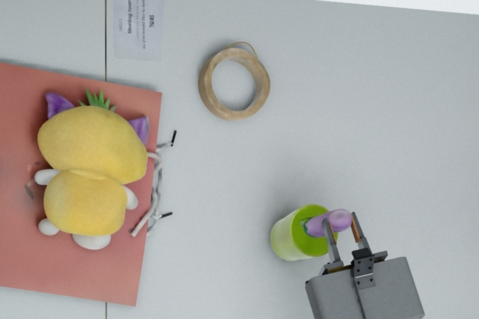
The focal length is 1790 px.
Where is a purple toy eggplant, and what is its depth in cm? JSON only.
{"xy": [339, 223], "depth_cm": 238.2}
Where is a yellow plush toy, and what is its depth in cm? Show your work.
Pixel: (95, 181)
Opposite edges: (85, 247), (96, 95)
Apparent size = sqrt((96 - 85)^2 + (247 - 95)^2) = 152 px
Actual size: about 20.7 cm
Depth = focal length * actual size / apparent size = 1790 * 20.7 / 152 = 243.8 cm
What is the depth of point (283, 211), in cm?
255.4
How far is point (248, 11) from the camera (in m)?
2.578
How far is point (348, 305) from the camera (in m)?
2.332
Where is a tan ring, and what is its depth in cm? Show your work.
Pixel: (208, 91)
Opposite edges: (215, 54), (252, 115)
Apparent size = sqrt((252 - 215)^2 + (115 - 54)^2) = 71 px
Actual size: about 10.0 cm
Depth = focal length * actual size / apparent size = 1790 * 10.0 / 71 = 252.1 cm
